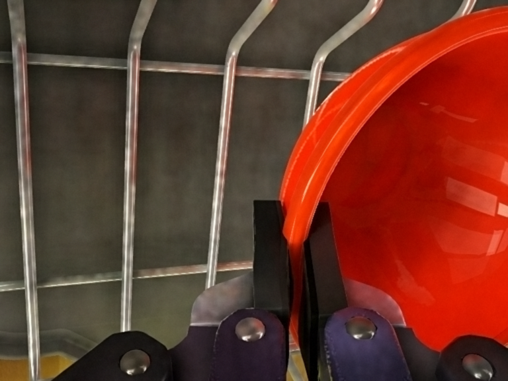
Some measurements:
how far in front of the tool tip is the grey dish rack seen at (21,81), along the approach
3.1 cm
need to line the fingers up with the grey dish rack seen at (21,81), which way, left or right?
left
